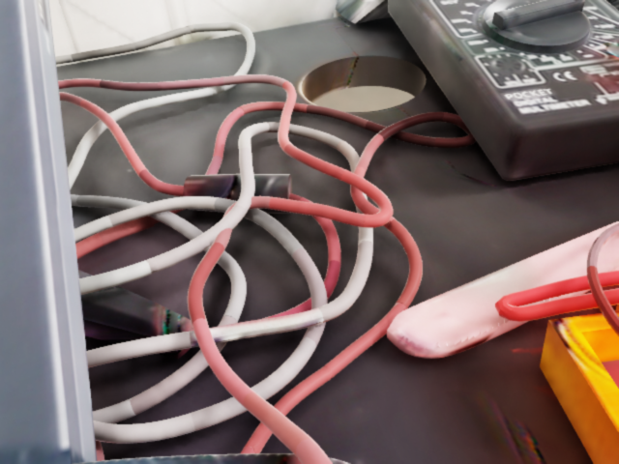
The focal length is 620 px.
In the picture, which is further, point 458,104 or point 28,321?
point 458,104

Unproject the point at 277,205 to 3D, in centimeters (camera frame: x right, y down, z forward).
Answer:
(-1.0, -0.8, 18.6)

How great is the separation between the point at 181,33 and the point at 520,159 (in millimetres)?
205

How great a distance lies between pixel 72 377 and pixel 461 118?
0.548 ft

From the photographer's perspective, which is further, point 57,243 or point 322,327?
point 322,327

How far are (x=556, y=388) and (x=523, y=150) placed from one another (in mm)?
82

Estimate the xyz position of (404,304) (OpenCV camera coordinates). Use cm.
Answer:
(2.6, 1.9, 16.8)

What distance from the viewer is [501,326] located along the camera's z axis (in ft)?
0.515

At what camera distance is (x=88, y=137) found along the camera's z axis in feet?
0.783

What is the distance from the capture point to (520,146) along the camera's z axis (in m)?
0.195

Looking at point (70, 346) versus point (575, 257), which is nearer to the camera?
point (70, 346)

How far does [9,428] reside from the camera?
4.15 inches

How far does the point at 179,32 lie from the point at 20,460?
26.8cm

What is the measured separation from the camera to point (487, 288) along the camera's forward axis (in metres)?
0.166

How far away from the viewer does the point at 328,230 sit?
190 millimetres

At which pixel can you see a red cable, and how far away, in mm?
(415, 275), 173 mm

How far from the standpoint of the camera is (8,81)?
0.123 m

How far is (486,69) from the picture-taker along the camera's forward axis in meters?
0.214
